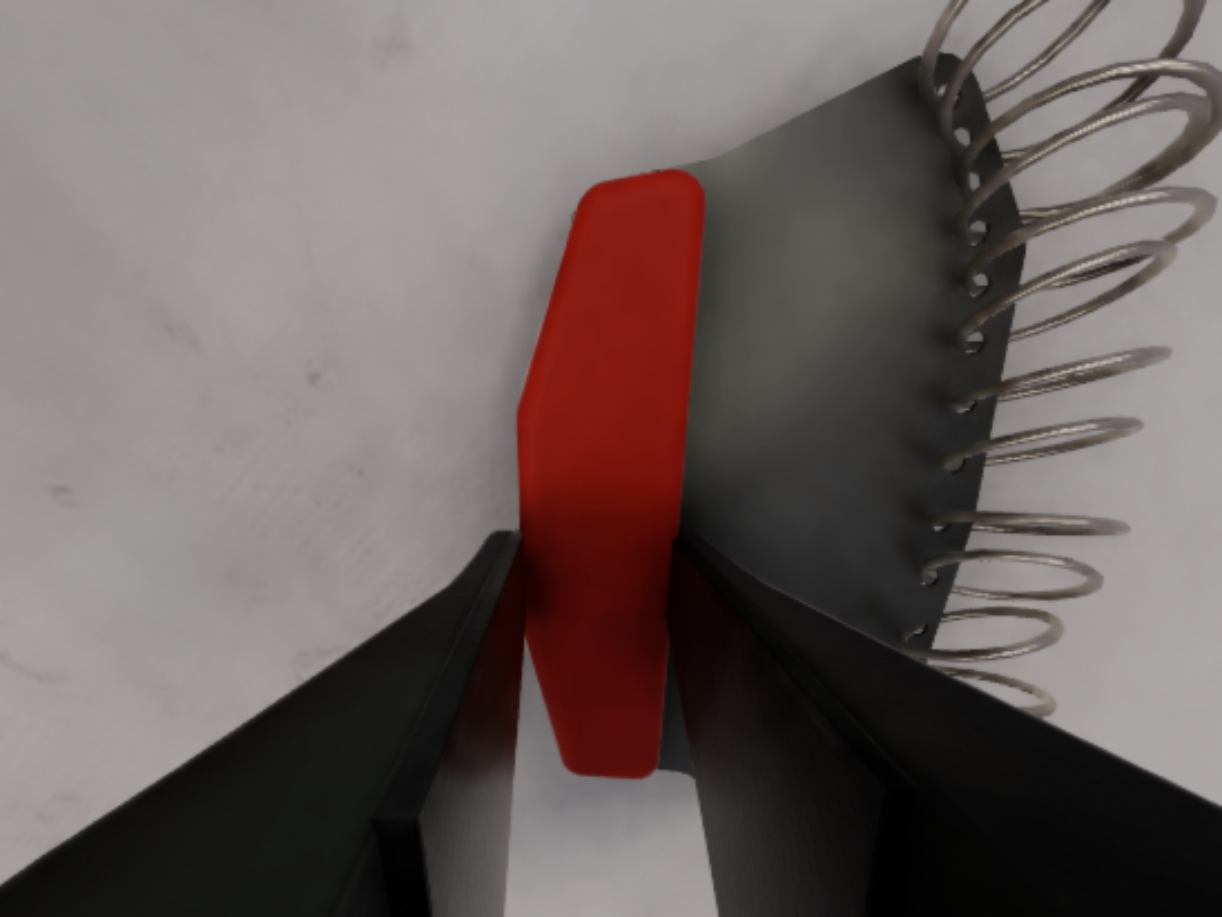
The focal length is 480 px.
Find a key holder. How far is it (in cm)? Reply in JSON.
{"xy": [832, 333], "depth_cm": 8.2}
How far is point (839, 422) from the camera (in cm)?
8.7
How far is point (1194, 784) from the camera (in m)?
0.145
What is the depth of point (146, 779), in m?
0.152
